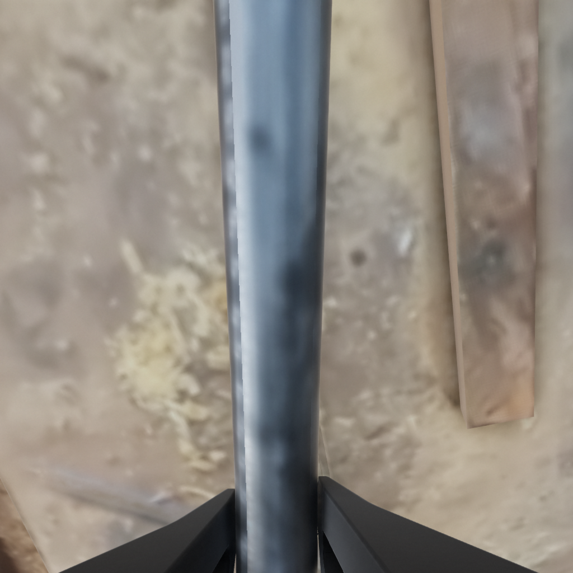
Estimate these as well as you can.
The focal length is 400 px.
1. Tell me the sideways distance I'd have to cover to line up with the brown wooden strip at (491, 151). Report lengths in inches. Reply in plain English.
Something like 2.3 inches right.
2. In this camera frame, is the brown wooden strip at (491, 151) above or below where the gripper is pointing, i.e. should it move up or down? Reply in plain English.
Looks like up.
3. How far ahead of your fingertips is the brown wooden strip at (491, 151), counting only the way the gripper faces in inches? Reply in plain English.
Roughly 0.4 inches ahead of the tips.
